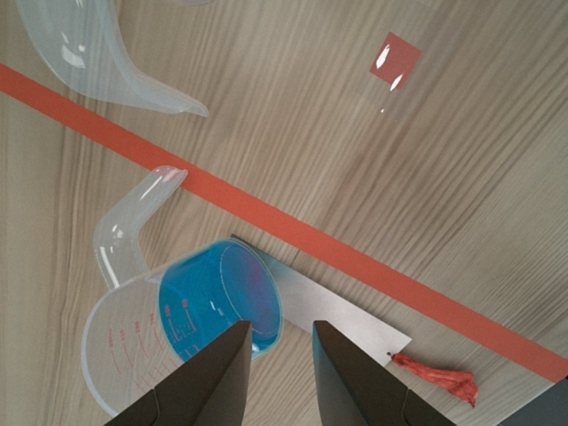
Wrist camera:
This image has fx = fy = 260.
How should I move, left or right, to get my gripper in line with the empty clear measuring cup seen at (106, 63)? Left.
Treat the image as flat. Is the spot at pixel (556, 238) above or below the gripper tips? Above.
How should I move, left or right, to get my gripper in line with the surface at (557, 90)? Right.
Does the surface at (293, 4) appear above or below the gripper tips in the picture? Above.
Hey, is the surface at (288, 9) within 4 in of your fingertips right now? Nope.
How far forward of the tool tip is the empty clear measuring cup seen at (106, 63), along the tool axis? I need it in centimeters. 3.6 cm.
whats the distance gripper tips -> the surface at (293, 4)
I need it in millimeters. 160 mm.
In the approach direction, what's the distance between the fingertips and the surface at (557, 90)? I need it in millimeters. 62 mm.
